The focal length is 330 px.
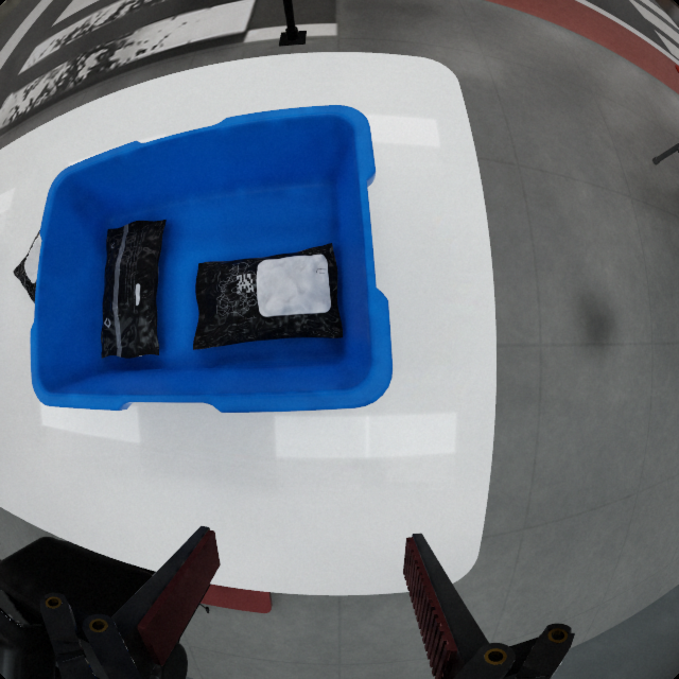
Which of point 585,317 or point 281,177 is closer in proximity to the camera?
point 281,177

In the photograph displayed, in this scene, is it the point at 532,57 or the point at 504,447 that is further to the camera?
the point at 532,57

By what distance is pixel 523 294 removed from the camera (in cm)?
85.9

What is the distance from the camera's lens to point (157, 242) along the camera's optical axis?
0.277 m

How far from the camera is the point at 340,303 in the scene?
285 millimetres

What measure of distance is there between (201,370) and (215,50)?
1417mm

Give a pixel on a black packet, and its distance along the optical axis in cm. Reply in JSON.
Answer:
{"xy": [310, 296], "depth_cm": 26.5}

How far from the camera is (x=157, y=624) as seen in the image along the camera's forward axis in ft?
0.211

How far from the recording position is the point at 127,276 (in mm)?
267

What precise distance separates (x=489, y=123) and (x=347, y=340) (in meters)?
1.100

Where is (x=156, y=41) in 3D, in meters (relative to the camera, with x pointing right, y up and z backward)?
(-0.863, 1.403, -0.915)

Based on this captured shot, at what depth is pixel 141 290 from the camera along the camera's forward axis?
268 mm

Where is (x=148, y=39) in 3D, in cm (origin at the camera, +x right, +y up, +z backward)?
(-93.1, 145.6, -91.7)

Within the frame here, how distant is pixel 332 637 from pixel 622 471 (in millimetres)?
1205

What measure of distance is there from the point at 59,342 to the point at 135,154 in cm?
18.6

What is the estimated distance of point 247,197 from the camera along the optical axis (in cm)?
29.3

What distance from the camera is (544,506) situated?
82.9 centimetres

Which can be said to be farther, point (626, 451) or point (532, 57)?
point (532, 57)
